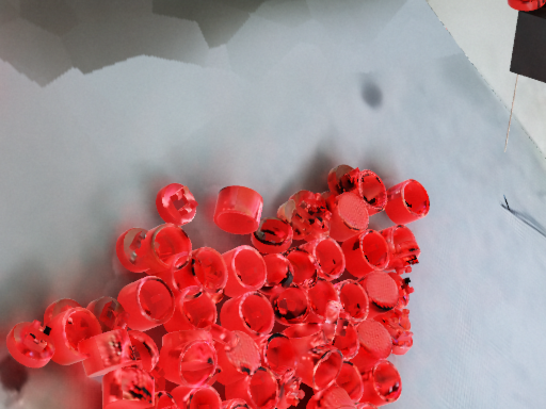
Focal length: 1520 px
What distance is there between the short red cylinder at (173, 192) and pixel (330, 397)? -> 80 millimetres
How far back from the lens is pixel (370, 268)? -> 509 millimetres
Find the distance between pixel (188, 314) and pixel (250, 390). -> 29 millimetres
